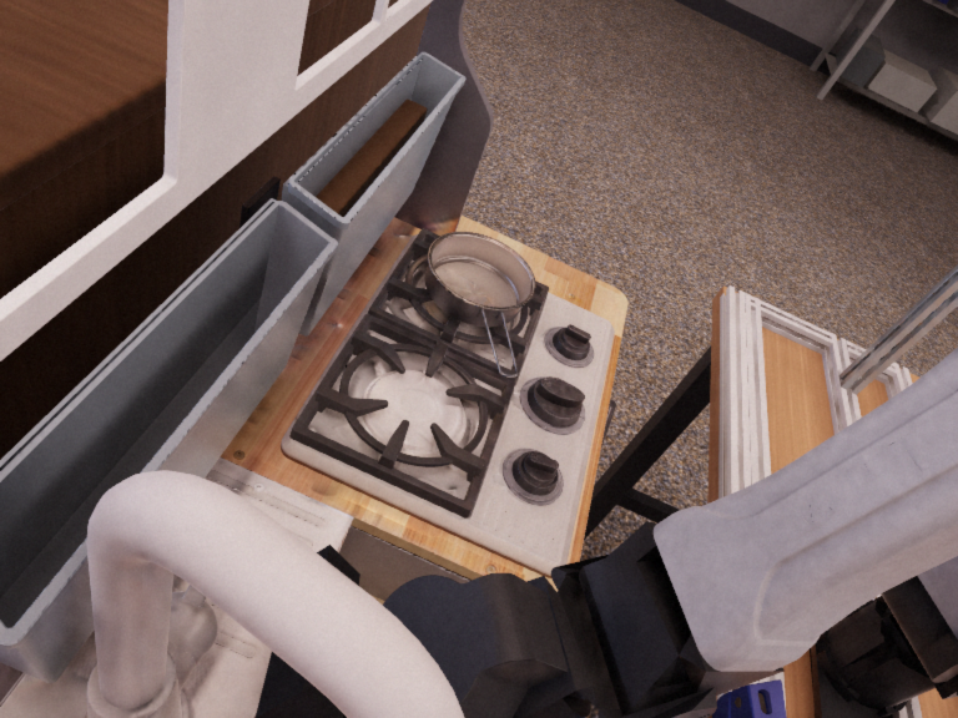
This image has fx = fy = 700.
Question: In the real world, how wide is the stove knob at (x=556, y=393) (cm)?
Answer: For the stove knob at (x=556, y=393), the width is 4.7 centimeters.

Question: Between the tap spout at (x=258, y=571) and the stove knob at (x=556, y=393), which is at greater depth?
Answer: From the camera's viewpoint, the farther of the tap spout at (x=258, y=571) and the stove knob at (x=556, y=393) is the stove knob.

